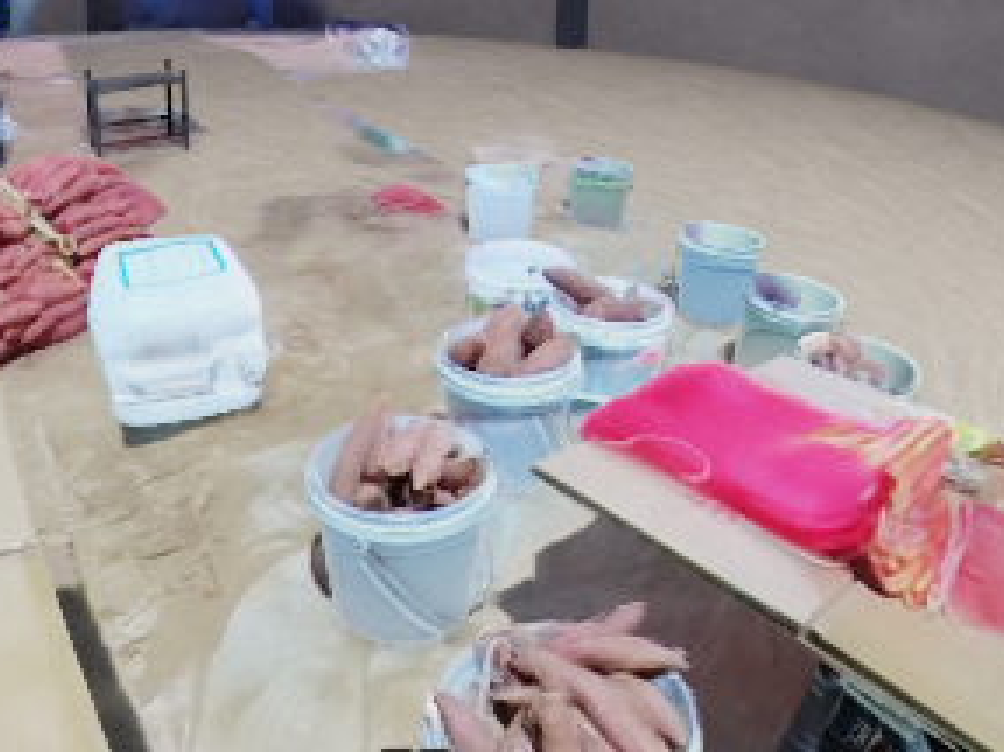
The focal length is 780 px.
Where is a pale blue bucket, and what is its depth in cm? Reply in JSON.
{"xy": [411, 557], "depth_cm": 78.0}
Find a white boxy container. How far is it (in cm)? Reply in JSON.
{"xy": [162, 306], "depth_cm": 117.8}
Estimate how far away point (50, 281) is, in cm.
153.2
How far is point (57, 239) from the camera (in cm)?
162.5
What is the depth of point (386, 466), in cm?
76.7
